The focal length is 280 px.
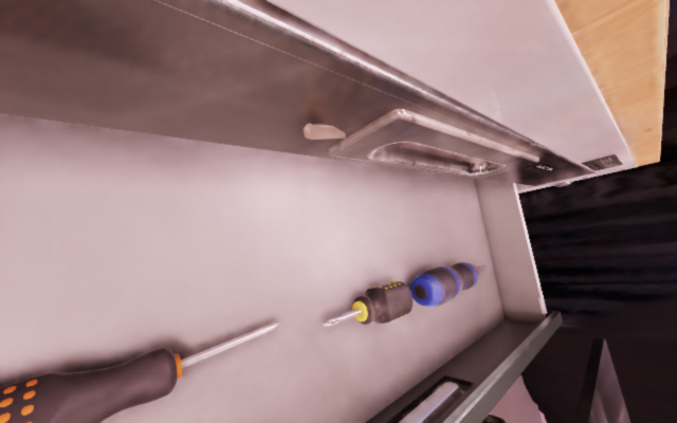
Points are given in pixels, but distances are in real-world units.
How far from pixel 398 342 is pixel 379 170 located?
18.3 centimetres

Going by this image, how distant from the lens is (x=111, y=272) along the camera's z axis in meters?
0.15

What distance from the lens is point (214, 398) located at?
0.549ft

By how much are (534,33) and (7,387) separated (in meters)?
0.23

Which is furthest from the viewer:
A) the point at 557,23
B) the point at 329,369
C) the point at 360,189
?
the point at 360,189

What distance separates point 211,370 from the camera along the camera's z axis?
169 millimetres

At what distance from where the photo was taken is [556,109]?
0.14 m

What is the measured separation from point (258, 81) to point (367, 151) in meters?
0.08

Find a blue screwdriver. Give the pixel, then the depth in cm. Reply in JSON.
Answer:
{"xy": [467, 276], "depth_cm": 33.1}

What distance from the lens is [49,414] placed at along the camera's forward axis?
4.25 inches

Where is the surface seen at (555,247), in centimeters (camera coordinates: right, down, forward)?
(83.3, 14.0, 105.6)

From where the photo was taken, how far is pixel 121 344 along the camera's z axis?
146 millimetres

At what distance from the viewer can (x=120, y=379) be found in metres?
0.13

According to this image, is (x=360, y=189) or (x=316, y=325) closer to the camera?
(x=316, y=325)

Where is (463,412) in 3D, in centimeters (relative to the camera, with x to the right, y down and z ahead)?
(9.4, 15.1, 20.7)

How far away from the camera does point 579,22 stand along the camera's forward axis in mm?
82

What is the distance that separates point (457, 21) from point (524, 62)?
0.132ft

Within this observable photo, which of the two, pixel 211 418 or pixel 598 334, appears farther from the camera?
pixel 598 334
